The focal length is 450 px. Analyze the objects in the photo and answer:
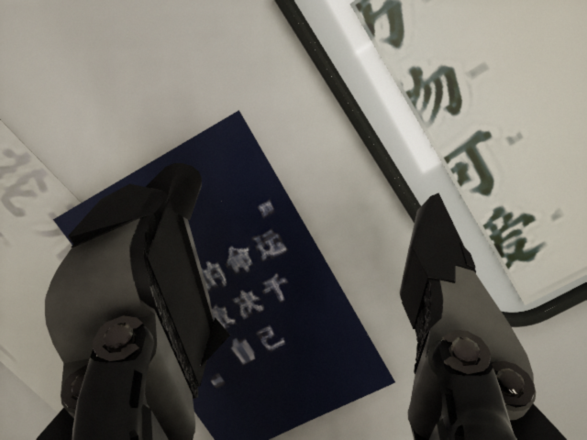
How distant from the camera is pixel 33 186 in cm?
19.5

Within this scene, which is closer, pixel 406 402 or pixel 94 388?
pixel 94 388

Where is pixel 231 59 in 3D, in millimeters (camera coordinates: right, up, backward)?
(-24, 63, -176)

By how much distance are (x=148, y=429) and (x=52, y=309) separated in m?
0.030

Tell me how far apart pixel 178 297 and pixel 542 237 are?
0.151 metres

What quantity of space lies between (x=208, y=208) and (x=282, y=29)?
3.04 inches

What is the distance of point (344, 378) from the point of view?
0.212 metres

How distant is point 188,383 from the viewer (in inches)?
4.39

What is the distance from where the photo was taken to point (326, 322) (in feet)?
0.671

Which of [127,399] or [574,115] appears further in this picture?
[574,115]

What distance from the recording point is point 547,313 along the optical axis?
19.3cm

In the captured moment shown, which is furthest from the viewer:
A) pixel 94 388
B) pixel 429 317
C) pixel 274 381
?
pixel 274 381

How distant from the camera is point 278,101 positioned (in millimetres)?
180

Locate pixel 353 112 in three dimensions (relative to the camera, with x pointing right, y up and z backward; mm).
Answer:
(23, 41, -173)

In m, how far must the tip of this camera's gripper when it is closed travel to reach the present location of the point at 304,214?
0.060

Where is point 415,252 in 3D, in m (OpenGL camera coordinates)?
(0.030, -0.008, -0.110)

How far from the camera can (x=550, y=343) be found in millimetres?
204

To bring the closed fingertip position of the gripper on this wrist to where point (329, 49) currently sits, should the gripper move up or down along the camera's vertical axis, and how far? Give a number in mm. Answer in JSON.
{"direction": "up", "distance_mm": 63}

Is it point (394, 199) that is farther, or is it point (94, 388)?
point (394, 199)

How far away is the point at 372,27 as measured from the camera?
0.165 m

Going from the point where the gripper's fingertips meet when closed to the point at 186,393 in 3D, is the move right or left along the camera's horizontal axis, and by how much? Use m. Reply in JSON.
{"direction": "left", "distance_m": 0.030}

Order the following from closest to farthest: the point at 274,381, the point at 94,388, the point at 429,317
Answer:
the point at 94,388 < the point at 429,317 < the point at 274,381

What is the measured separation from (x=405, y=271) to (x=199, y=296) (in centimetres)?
5.5

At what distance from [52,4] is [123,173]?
6.9 cm

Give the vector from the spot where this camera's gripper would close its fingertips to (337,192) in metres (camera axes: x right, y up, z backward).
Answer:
(0.014, 0.010, -0.057)

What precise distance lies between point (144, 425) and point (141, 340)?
0.014 meters

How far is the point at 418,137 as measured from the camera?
0.177 meters
